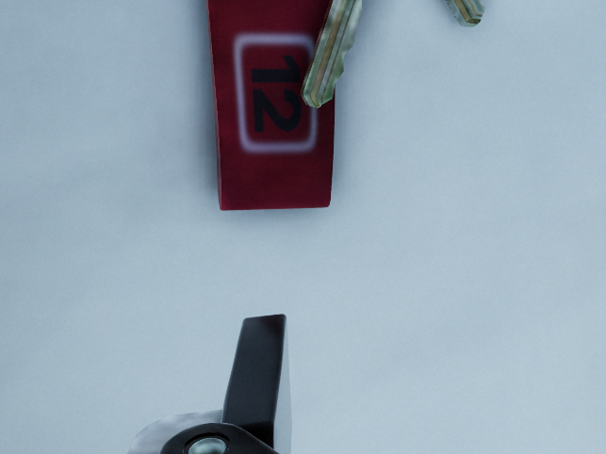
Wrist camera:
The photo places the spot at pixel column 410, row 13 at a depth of 227 mm.
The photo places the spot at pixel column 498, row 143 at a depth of 243 mm.
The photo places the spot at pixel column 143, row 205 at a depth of 235 mm.
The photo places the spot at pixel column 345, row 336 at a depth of 258 mm.
